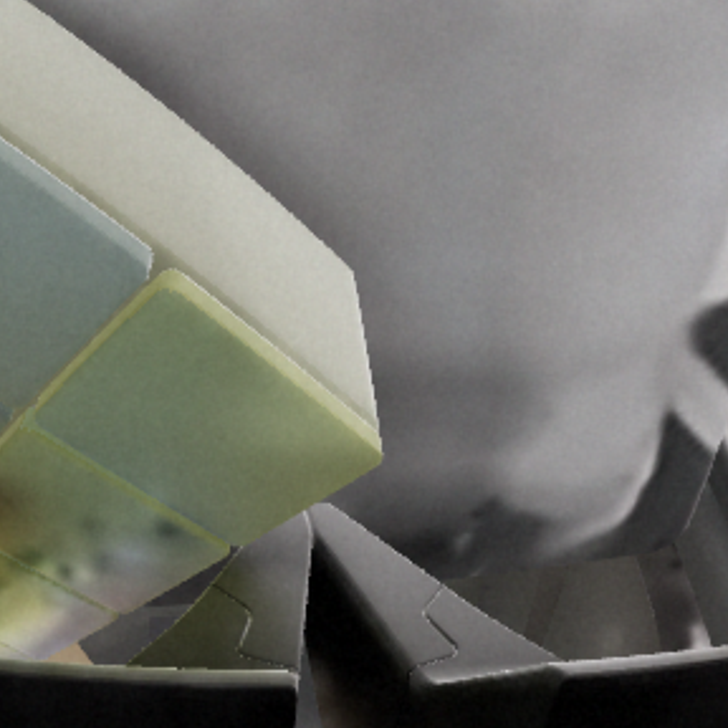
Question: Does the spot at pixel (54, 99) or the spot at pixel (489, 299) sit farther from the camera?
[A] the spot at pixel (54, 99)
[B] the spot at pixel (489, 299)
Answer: [B]

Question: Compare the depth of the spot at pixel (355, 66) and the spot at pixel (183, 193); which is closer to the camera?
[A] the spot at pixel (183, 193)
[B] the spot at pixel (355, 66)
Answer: [A]

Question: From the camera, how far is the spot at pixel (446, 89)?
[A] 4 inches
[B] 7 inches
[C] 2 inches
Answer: [A]

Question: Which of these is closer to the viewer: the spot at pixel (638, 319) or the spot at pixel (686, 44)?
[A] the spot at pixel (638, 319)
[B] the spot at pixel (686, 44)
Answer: [B]

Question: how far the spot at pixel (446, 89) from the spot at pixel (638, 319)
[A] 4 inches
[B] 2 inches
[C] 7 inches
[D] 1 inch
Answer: [B]

